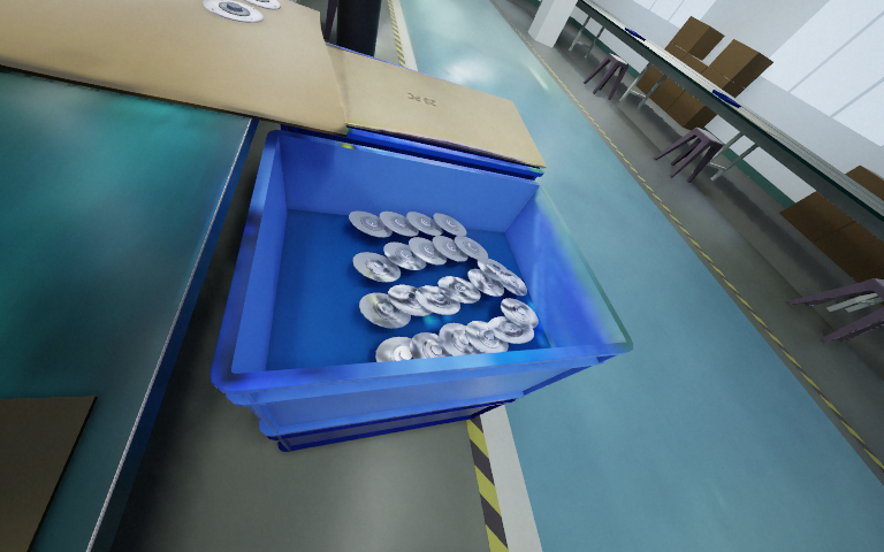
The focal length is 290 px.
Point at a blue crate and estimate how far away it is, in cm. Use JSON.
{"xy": [313, 390], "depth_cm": 34.9}
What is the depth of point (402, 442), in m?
0.868
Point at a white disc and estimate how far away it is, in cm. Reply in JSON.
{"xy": [235, 7], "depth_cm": 54.0}
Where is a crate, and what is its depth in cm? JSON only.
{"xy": [450, 419], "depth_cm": 94.2}
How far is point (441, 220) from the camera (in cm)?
69.7
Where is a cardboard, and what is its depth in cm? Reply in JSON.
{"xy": [480, 120], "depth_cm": 77.9}
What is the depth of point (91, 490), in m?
0.172
